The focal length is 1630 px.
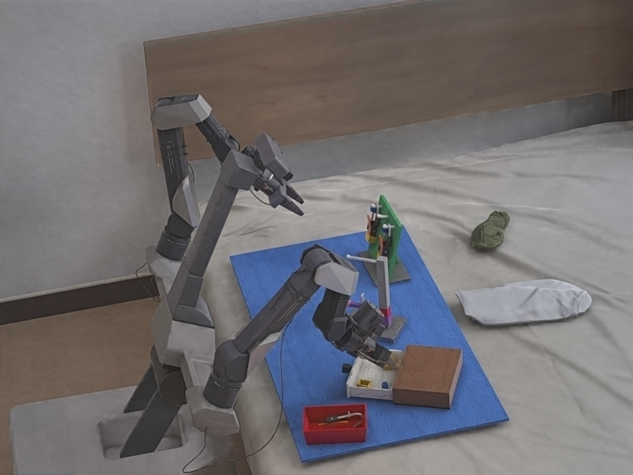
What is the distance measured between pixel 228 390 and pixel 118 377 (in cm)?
116.2

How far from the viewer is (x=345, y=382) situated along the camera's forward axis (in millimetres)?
4067

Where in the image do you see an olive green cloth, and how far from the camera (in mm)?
(491,240), 4532 mm

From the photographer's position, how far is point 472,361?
13.459 feet

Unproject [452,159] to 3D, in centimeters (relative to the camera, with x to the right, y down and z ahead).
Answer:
(42.0, -24.0, 501.9)

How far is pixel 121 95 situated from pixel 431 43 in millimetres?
945

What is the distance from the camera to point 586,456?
3.79 m

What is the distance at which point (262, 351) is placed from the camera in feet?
12.39

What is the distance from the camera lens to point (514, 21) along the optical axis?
4.95 meters

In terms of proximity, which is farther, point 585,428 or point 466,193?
point 466,193

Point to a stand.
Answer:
(392, 329)

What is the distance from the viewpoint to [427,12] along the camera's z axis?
4875mm

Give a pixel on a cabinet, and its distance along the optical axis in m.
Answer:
(412, 385), 3.952 m

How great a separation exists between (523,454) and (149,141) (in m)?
1.74

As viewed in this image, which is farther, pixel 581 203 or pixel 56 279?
pixel 56 279

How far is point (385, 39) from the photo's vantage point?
16.030 feet

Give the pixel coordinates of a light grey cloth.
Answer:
(548,303)

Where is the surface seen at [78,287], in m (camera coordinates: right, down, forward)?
(-0.755, 0.158, 5.172)

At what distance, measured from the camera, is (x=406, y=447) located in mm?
3860

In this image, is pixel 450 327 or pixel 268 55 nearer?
pixel 450 327

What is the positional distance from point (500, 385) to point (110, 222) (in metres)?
1.57
